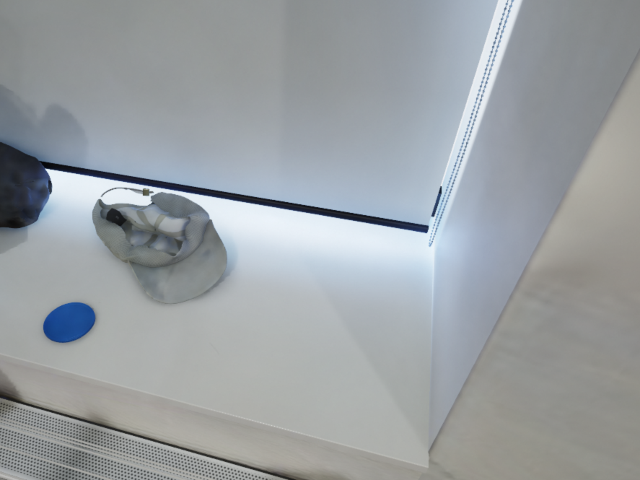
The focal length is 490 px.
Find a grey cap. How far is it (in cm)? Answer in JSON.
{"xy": [164, 240], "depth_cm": 91.0}
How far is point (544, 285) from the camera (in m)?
0.41
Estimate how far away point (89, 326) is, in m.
0.77
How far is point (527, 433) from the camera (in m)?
0.55
